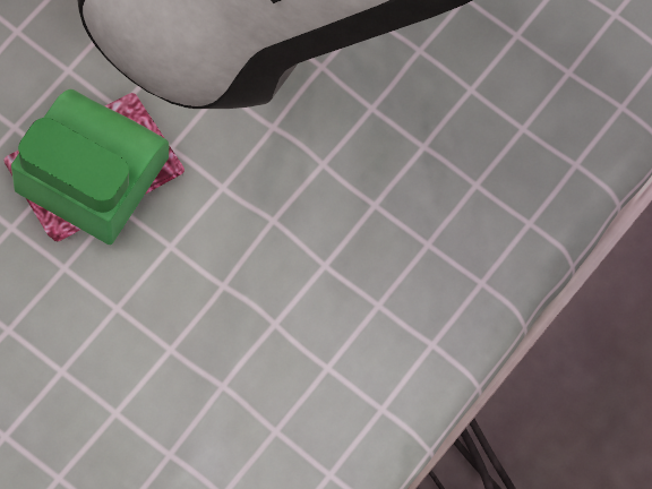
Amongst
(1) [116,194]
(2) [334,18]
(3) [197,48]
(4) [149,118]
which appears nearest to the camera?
(2) [334,18]

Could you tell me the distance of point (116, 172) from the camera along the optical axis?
1105 mm

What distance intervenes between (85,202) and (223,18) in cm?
37.9

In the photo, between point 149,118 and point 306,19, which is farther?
point 149,118

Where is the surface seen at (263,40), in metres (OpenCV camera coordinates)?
(-0.023, -0.075, 0.749)

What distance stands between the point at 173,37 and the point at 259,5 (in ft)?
0.171

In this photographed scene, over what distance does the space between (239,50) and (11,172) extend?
1.392ft

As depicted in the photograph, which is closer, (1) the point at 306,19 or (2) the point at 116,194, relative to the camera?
(1) the point at 306,19

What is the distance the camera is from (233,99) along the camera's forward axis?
0.798 metres

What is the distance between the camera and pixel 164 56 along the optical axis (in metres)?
0.779

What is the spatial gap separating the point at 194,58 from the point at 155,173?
38.9 cm

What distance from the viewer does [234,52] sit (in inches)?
30.04

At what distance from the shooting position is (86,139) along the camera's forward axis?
1110 mm

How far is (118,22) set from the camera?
780mm

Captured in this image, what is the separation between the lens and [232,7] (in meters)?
0.740

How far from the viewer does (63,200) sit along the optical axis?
1123 mm

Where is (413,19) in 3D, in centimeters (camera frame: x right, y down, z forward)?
(3.0, -7.7, 69.6)

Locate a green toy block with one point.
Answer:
(99,151)
